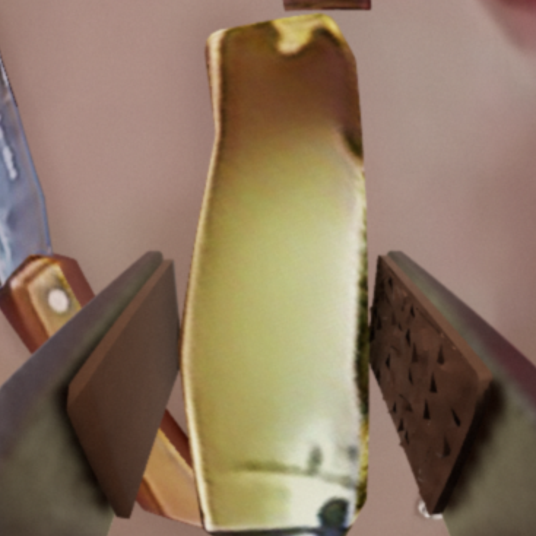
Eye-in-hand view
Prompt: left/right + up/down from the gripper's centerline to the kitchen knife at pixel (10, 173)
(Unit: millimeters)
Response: left 93 and up 32

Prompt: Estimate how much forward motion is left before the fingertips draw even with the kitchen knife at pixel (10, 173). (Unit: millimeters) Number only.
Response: 44

